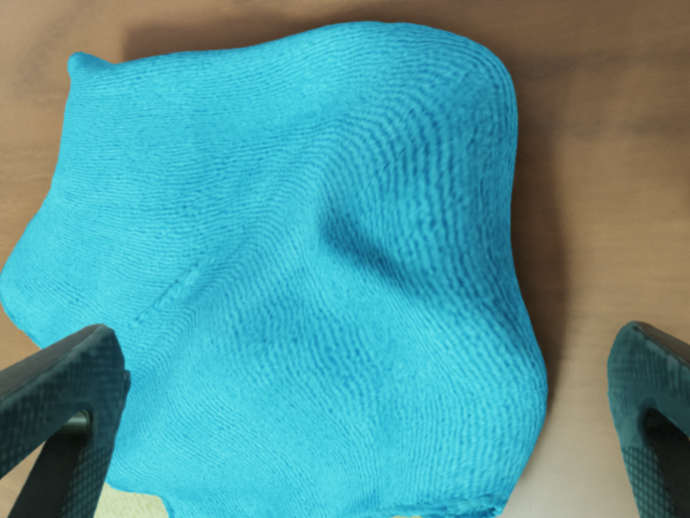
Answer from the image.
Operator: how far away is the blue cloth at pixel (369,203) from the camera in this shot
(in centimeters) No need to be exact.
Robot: Relative to the camera, the blue cloth at pixel (369,203) sits at a depth of 11 centimeters.
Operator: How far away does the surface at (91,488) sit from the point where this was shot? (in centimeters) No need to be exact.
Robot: The camera sees the surface at (91,488) at a depth of 9 centimeters.
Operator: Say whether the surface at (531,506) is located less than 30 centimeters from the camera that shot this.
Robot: yep
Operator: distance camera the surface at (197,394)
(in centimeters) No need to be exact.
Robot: The surface at (197,394) lies at roughly 14 centimeters from the camera.
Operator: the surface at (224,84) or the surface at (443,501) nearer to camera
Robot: Checking the surface at (224,84) against the surface at (443,501), the one with less depth is the surface at (443,501).
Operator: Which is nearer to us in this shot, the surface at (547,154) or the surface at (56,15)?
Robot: Depth-wise, of the surface at (547,154) and the surface at (56,15), the nearer is the surface at (547,154).
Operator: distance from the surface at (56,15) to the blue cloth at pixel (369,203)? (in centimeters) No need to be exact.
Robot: From the surface at (56,15) to the blue cloth at pixel (369,203) it is 21 centimeters.
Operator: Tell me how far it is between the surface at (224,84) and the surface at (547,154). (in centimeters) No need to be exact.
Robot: The surface at (547,154) lies at a distance from the surface at (224,84) of about 10 centimeters.
